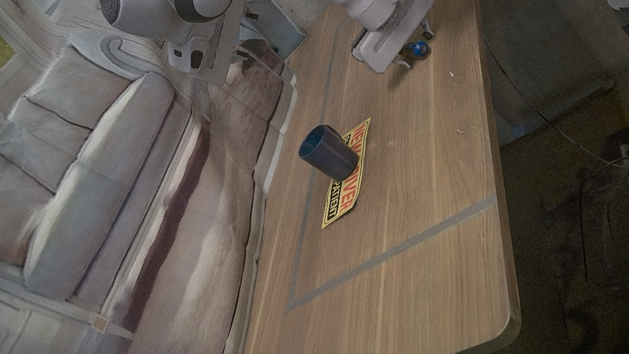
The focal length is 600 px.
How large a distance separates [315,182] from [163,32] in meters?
0.525

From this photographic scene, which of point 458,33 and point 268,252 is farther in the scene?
point 268,252

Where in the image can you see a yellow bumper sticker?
[343, 200]

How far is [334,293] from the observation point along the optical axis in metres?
1.036

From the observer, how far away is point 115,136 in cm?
127.6

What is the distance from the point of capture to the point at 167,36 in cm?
96.9

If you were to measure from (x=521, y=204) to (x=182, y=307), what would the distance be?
1.380 m

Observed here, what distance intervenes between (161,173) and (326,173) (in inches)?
13.82

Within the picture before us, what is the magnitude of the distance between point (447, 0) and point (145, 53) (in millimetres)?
698

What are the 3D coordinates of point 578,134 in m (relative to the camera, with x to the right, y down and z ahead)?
(0.906, -0.147, 2.064)

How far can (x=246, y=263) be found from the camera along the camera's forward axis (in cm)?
128.7

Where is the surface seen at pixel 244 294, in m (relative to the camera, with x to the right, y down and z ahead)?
(-0.144, 0.241, 1.237)

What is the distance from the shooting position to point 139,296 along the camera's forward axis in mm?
1069

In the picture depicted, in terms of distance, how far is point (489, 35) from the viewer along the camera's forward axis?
206.9 cm

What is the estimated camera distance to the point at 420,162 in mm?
1060

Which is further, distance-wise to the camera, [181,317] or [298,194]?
[298,194]

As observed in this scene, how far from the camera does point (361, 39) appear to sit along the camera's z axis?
125.1 cm

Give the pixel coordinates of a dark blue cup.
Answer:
[331,161]

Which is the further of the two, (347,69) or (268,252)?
(347,69)
